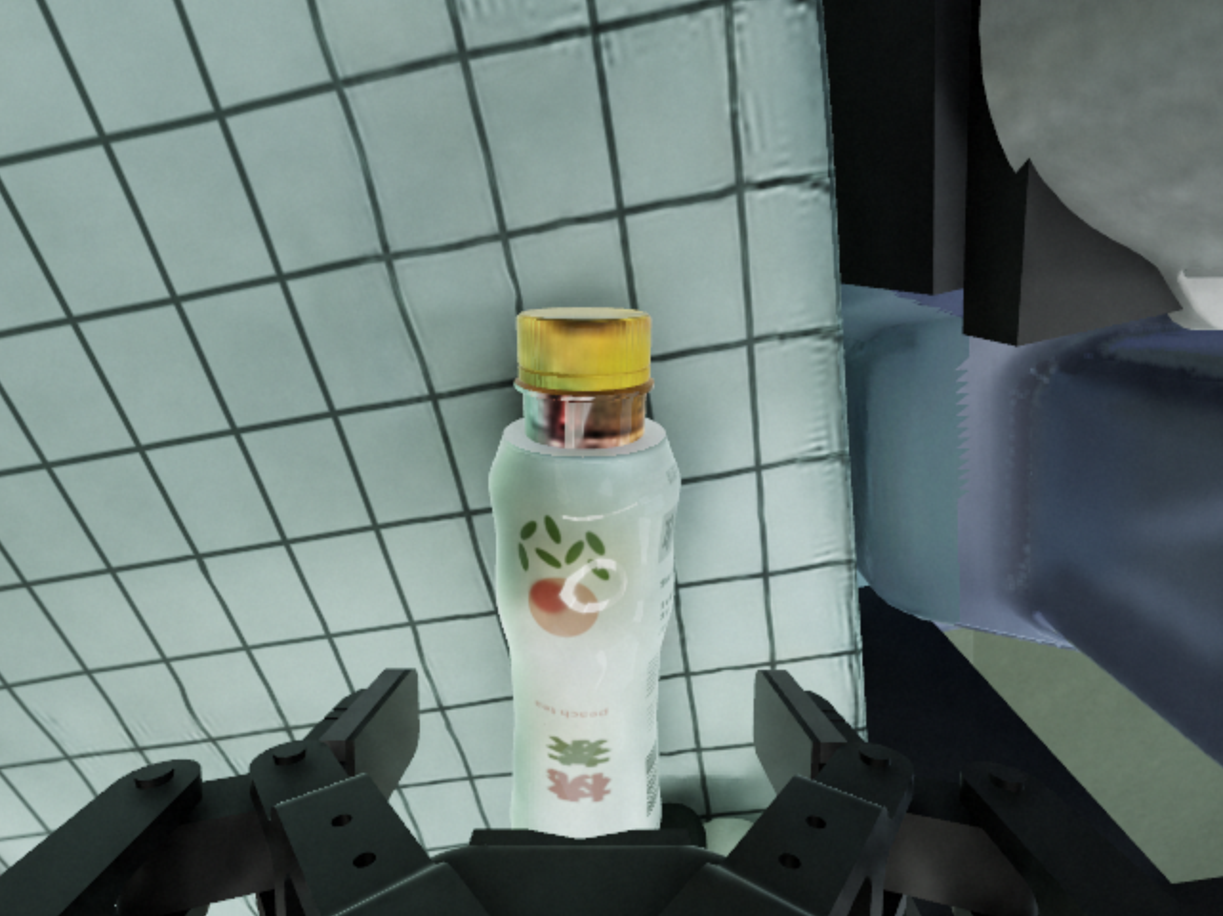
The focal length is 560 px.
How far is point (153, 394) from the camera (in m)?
0.199
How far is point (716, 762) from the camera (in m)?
0.270
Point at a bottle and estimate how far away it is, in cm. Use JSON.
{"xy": [586, 537], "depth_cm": 15.5}
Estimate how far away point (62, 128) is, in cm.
16.7
